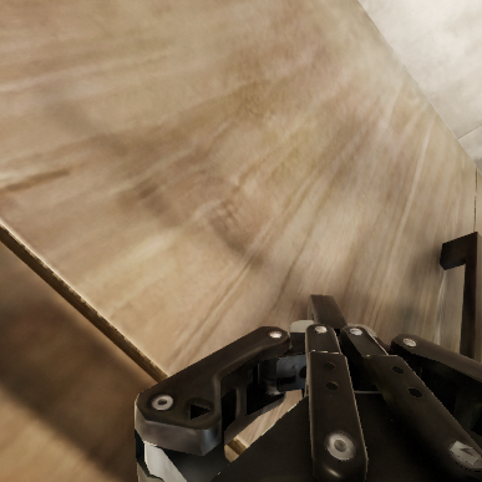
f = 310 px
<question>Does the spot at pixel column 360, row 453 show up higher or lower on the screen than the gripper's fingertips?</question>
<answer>lower</answer>
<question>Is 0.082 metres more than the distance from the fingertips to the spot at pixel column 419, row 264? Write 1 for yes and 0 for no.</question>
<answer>0</answer>
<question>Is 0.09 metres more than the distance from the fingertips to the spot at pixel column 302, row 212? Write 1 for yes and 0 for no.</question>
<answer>1</answer>
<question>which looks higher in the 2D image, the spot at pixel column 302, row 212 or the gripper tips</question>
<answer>the spot at pixel column 302, row 212</answer>
